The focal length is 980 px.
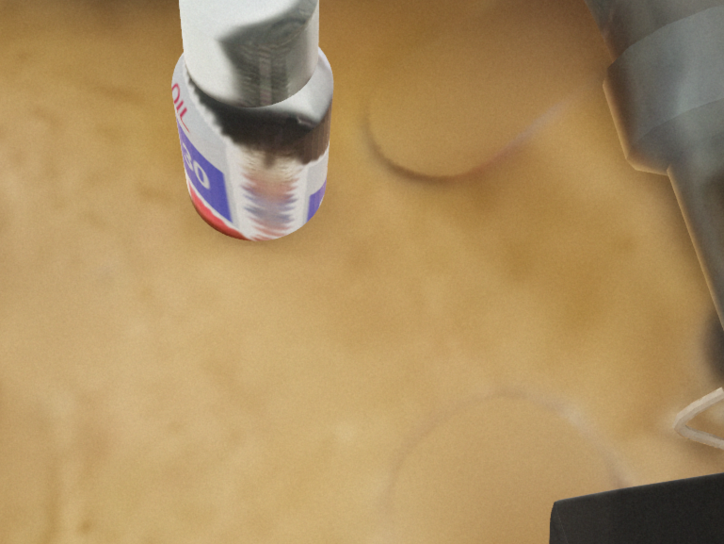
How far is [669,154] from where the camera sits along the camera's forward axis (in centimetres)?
22.8

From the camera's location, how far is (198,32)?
0.178 m

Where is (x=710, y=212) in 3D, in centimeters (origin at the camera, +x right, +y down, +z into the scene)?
(7.5, -1.3, 22.1)

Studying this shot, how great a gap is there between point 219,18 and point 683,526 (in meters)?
0.136

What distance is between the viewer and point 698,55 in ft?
0.711

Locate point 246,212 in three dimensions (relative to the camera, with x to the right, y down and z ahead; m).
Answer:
(-0.026, -0.013, 0.221)

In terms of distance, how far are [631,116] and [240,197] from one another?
9.0 cm

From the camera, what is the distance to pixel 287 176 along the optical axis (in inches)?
8.32

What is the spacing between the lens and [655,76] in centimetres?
22.2

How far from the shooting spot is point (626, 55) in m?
0.229

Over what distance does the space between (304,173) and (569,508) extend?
0.139m

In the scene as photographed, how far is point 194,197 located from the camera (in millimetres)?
229

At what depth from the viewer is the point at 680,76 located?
0.715 feet
